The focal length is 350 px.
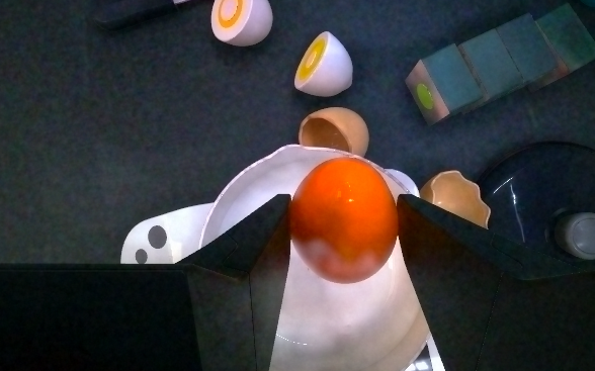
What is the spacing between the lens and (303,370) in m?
0.181

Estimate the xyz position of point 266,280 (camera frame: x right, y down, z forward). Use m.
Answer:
(-0.006, 0.020, 0.074)

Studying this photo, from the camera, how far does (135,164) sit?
0.796 feet

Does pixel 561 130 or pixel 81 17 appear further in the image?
pixel 81 17

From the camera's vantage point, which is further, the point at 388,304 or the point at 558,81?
the point at 558,81

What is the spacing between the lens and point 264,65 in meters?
0.242

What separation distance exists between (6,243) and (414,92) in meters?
0.291

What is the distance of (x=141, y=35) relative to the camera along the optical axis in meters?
0.247

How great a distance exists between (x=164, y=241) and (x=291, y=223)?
12.9 cm

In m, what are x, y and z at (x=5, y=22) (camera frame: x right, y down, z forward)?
(-0.207, -0.116, 0.253)

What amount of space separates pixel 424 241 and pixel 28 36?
0.984 feet

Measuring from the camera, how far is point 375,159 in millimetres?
234

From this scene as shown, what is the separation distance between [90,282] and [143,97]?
0.235 meters

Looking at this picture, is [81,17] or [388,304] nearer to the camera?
[388,304]

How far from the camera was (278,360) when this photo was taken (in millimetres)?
183

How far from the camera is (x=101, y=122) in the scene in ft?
0.805

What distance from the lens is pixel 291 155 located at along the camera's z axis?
0.175 metres
